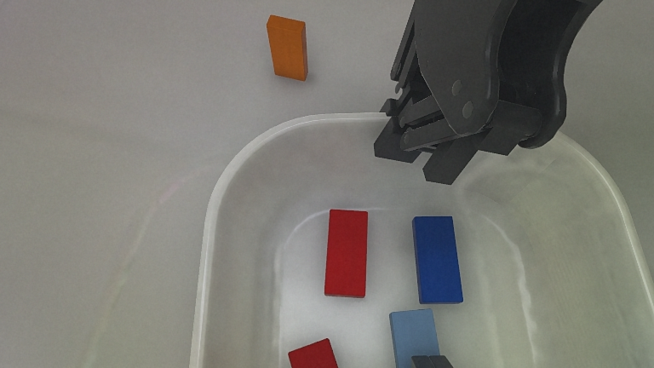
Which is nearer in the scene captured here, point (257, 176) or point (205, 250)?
point (205, 250)

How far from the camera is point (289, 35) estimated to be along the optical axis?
0.223 m

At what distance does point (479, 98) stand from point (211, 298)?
0.361 ft

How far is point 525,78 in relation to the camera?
0.124 meters

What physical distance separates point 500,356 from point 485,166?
0.089 m

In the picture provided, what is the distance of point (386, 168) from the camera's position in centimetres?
20.7

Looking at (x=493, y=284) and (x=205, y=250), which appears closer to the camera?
(x=205, y=250)

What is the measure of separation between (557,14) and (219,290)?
5.54 inches

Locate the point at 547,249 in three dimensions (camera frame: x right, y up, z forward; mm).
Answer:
(105, -31, 202)

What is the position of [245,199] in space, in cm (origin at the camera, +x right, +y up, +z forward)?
(-3.5, -0.7, 18.2)

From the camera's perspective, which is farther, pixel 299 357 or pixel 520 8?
pixel 299 357

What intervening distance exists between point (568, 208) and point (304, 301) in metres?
0.127

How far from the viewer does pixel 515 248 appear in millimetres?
215

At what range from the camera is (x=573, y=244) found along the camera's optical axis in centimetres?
18.5

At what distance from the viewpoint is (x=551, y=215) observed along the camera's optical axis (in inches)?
7.71

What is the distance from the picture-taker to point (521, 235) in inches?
8.45

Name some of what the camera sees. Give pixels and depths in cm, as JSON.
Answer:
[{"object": "red domino", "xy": [348, 229], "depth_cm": 21.1}, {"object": "dark blue domino", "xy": [432, 250], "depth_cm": 20.7}, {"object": "orange domino", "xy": [288, 49], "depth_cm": 23.4}]

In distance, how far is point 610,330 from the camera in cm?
16.4
